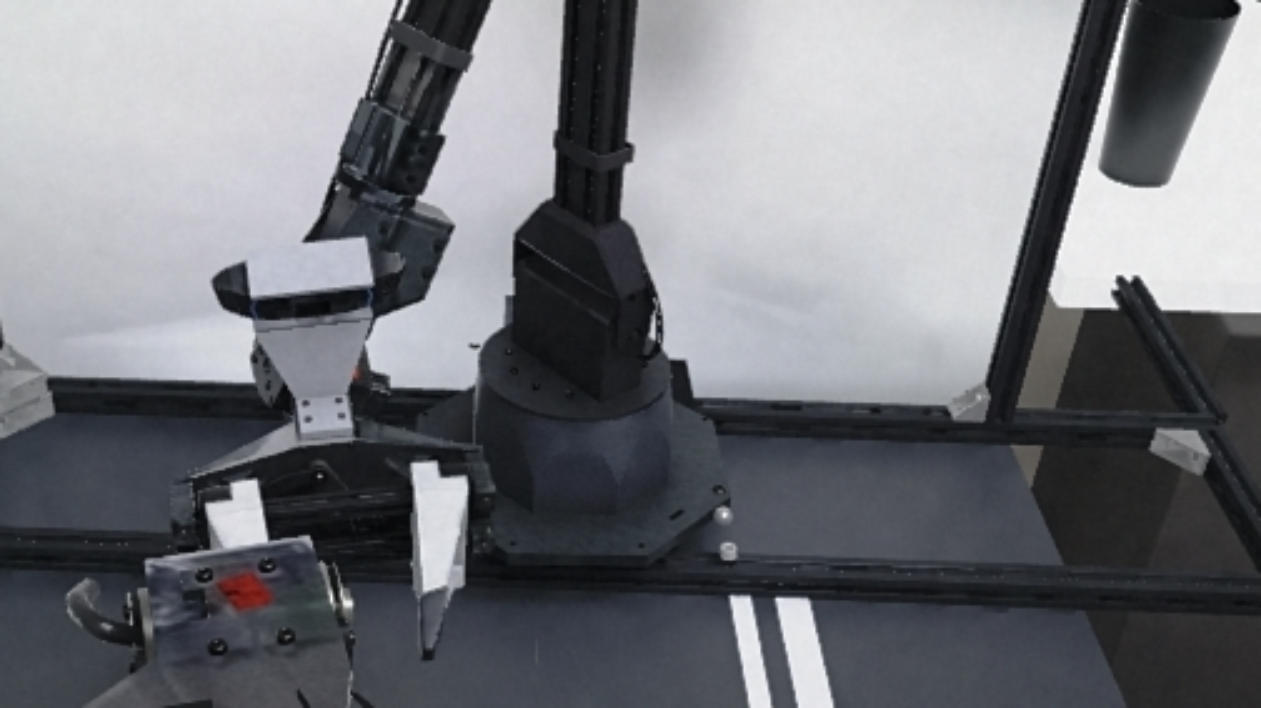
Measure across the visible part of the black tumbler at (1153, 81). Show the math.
Physical size ~ 8.0 cm
Edge pixels: (1116, 69), (1205, 99)
Apparent size = sqrt((1205 - 1116)**2 + (99 - 69)**2) = 94 px
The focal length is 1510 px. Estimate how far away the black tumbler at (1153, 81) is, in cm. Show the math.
Distance from the camera = focal length * physical size / apparent size = 1510 * 8.0 / 94 = 128.5 cm
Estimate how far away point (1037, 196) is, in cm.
99.1
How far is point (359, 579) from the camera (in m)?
0.966
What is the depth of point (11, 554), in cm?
96.6
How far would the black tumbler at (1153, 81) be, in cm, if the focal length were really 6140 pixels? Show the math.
Distance from the camera = focal length * physical size / apparent size = 6140 * 8.0 / 94 = 522.6 cm
